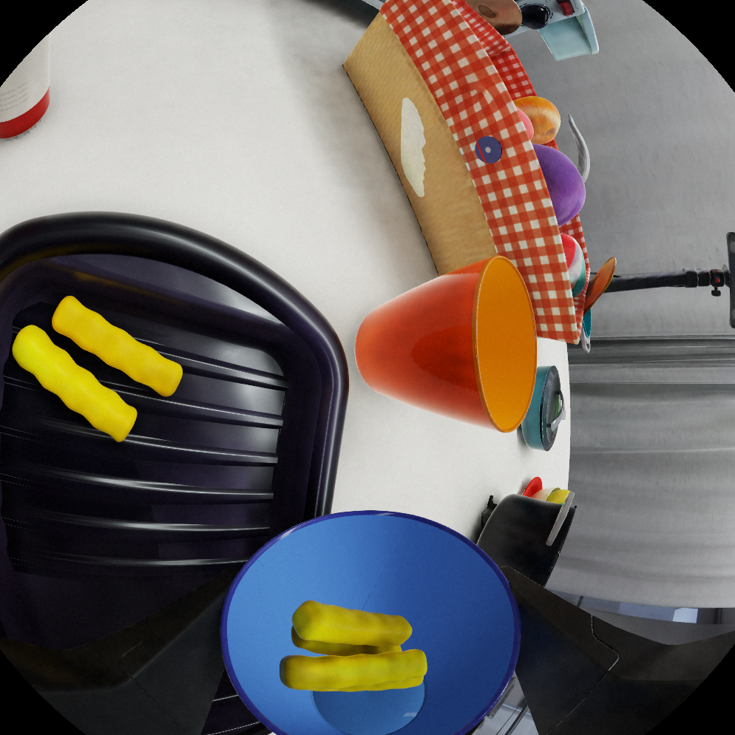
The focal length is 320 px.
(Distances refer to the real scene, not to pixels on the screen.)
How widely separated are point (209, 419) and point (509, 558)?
26.9 cm

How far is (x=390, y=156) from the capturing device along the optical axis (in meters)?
0.19

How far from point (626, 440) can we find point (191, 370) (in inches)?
49.66

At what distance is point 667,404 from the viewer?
0.71 m

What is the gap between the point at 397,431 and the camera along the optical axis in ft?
0.64

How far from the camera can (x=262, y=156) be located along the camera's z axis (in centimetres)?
12.9

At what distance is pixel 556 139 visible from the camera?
71.7 centimetres

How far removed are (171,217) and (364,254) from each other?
108 mm

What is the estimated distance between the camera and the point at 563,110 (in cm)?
64.2

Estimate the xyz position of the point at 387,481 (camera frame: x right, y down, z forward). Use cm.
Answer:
(1.3, 7.2, 19.0)

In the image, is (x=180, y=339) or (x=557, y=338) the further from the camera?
(x=557, y=338)

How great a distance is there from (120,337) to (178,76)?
5.38 inches

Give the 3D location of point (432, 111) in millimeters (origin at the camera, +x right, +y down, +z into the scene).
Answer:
(40, -154, 145)

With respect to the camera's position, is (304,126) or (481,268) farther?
(304,126)

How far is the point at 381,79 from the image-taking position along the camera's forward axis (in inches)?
5.92

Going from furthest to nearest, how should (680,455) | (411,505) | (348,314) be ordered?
(680,455), (411,505), (348,314)

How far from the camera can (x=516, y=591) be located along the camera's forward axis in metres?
0.06
